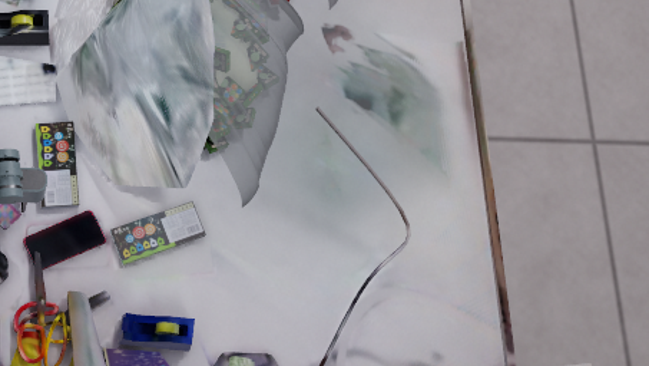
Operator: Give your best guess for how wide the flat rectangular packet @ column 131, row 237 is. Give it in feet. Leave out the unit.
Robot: 0.3
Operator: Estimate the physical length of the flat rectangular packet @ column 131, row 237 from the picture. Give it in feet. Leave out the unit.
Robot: 0.6
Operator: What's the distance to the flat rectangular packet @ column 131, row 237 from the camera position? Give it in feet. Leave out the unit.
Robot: 7.7
